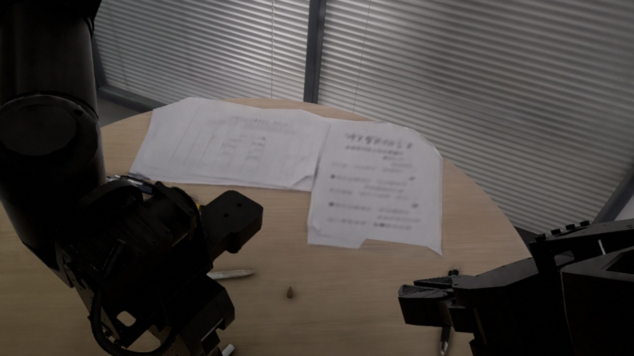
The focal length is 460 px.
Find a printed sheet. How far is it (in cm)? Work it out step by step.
Location: (363, 169)
Opposite edges: (315, 181), (441, 190)
Span in pixels = sqrt((441 - 315)**2 + (190 - 181)**2) = 126 px
Actual span ~ 22.1 cm
Distance from the camera = focal length * actual span / span in pixels = 460 * 22.1 / 126 = 80.7 cm
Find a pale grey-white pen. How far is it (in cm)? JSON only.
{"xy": [222, 275], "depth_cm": 63.7}
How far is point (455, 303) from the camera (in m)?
0.36
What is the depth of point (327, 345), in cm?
58.1
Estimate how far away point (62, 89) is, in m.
0.37
